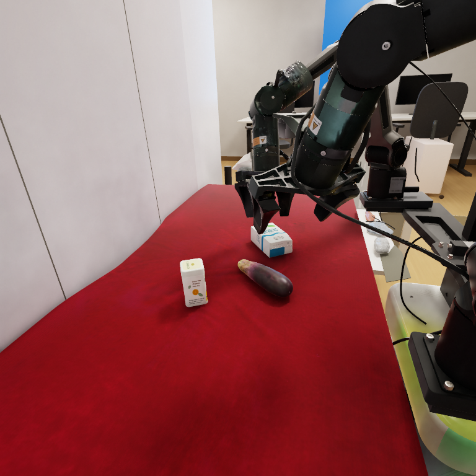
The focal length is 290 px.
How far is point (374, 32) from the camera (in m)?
0.227
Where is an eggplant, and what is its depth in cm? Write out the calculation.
Position in the image: (284, 290)
Opposite edges: (260, 286), (269, 267)
Size in the image = sqrt((269 - 260)^2 + (286 - 267)^2) = 21 px
True size: about 4.2 cm
Distance from the camera = focal length * true size / size in the image = 290 * 4.2 / 21 = 58.0 cm
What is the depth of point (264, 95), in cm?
59.1
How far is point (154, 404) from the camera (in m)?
0.383
